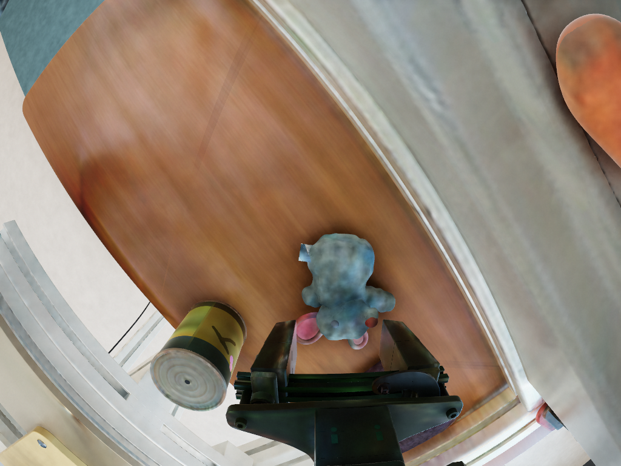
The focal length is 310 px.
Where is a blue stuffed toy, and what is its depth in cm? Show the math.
Pixel: (338, 280)
Endpoints: (344, 339), (348, 234)
Apparent span = √((348 − 344)² + (339 − 234)²) = 105 px
Physical span ≈ 5.8 cm
Depth = focal length × physical span ÷ apparent span = 310 × 5.8 ÷ 105 = 17.1 cm
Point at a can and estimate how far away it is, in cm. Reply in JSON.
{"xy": [201, 360], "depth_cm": 13.3}
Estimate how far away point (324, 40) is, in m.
0.118
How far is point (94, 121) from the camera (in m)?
0.160
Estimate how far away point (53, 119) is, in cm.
15.8
